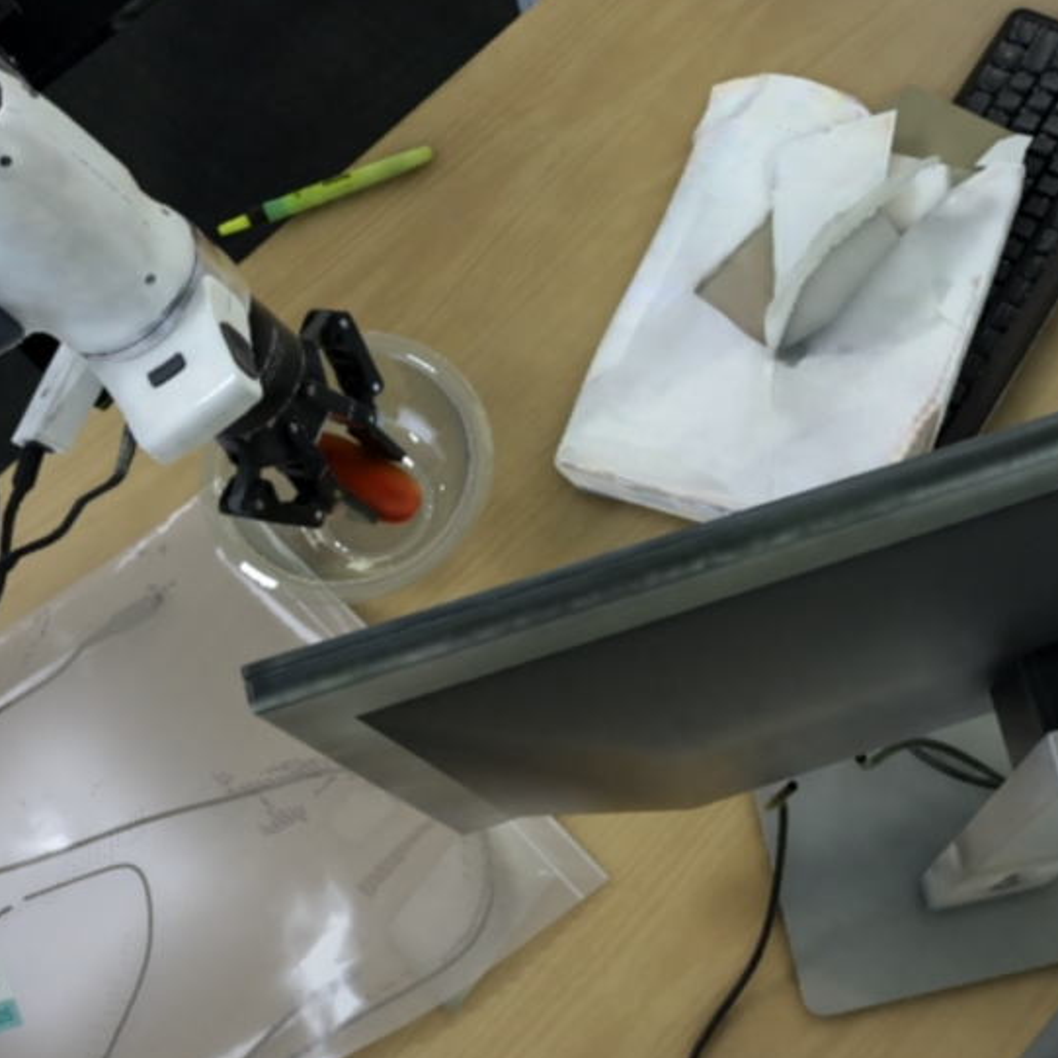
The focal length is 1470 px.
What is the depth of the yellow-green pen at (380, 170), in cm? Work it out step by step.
Actual span ≈ 8.3 cm
Endpoints: (320, 193), (431, 151)
Apparent span = sqrt((431 - 320)^2 + (193 - 151)^2) = 119 px
Depth = focal length * actual span / apparent span = 1470 * 8.3 / 119 = 102.5 cm
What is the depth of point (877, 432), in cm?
90.9
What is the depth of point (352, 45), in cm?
195.9
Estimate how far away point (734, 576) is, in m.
0.419
